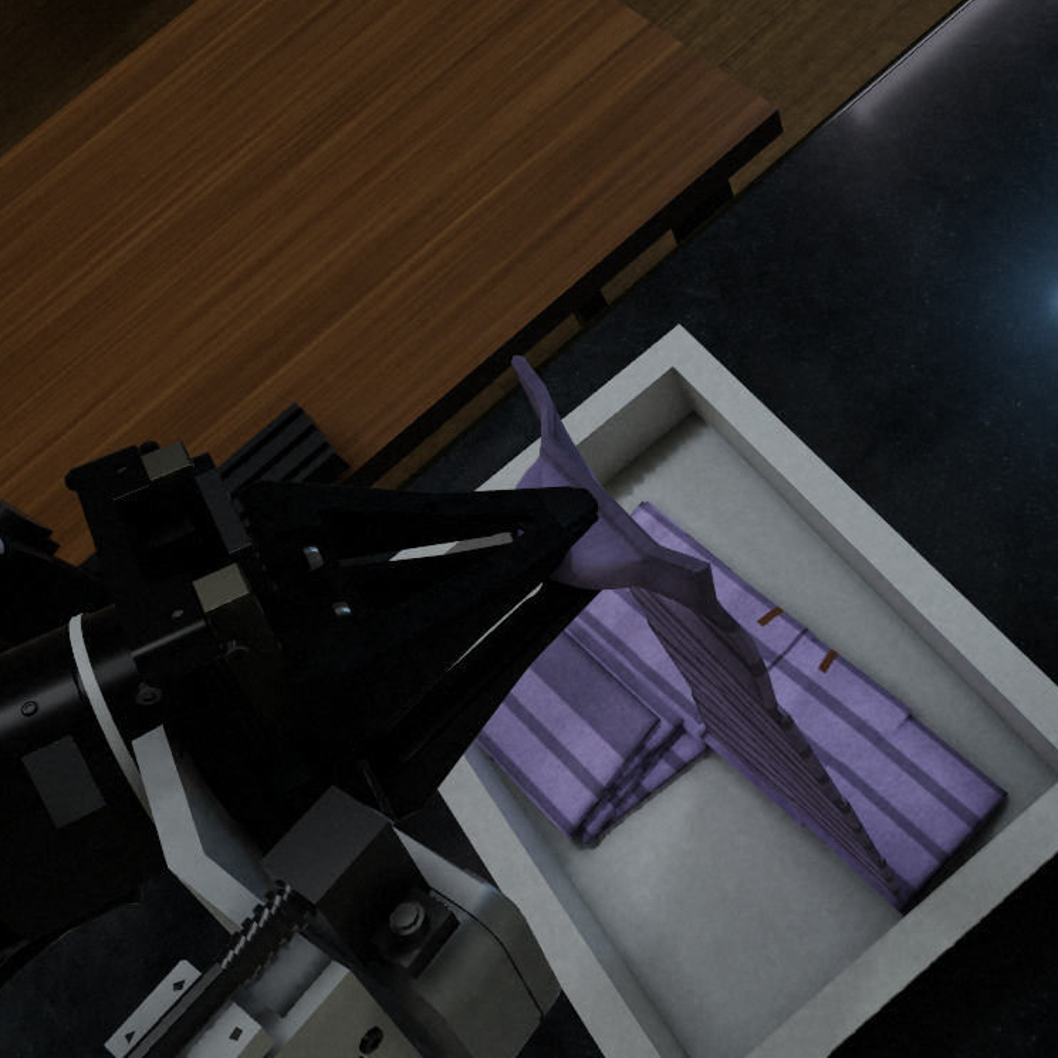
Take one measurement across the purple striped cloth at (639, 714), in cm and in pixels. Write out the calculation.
Actual size ≈ 17.6 cm
Endpoints: (548, 816), (752, 588)
Apparent size = sqrt((752 - 548)^2 + (816 - 588)^2) = 306 px
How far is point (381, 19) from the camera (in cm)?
100.6
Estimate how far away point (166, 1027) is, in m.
0.156
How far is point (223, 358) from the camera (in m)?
0.878
